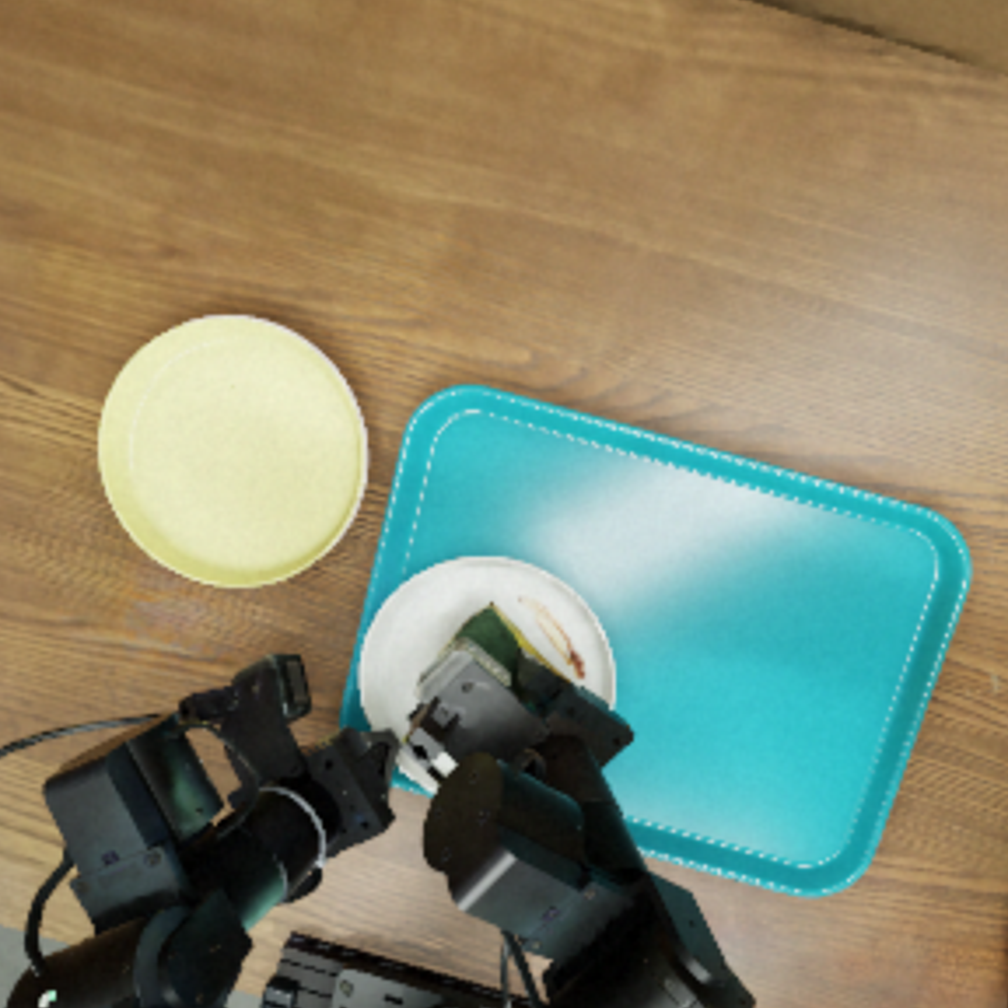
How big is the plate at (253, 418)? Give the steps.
Real size ≈ 18.4 cm
Edges: (136, 357), (328, 549)
Size in the image = √((328 − 136)² + (549 − 357)²) = 272 px
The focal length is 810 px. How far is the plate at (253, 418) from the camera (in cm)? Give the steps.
Depth = focal length × real size ÷ size in the image = 810 × 18.4 ÷ 272 = 54.8 cm
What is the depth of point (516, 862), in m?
0.355
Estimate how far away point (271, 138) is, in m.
0.554
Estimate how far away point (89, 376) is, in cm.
58.3
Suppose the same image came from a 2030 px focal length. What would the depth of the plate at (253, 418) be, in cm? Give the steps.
Depth = focal length × real size ÷ size in the image = 2030 × 18.4 ÷ 272 = 137.3 cm
